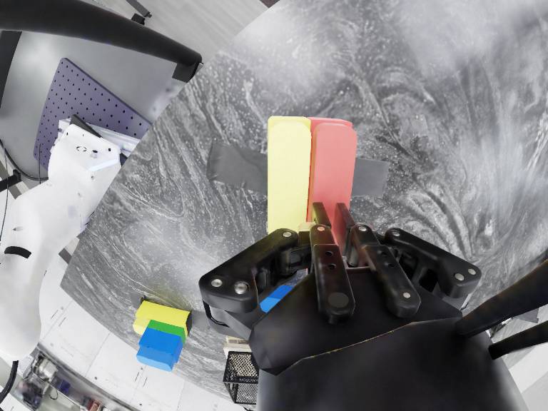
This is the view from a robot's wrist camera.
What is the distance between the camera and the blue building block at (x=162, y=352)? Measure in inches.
12.0 in, roughly.
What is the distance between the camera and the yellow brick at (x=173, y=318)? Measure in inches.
14.6 in, roughly.
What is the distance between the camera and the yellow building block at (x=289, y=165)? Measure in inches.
6.5 in, roughly.
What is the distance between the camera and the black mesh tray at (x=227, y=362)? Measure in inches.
12.8 in, roughly.
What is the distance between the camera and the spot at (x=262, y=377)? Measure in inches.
2.3 in, roughly.
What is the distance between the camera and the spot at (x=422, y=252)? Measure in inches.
4.2 in, roughly.
